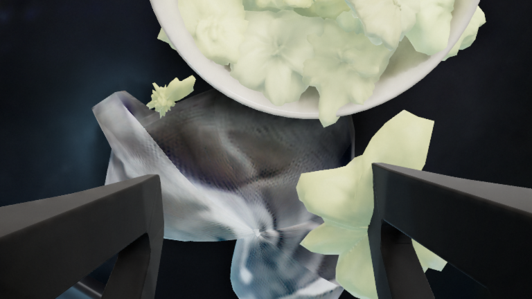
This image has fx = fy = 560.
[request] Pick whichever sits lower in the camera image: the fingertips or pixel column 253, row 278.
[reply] pixel column 253, row 278
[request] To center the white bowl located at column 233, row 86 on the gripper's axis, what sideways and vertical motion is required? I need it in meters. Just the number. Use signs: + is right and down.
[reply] [-0.013, 0.010]
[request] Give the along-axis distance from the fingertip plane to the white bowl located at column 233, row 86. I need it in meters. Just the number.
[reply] 0.111
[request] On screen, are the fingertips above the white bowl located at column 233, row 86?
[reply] no
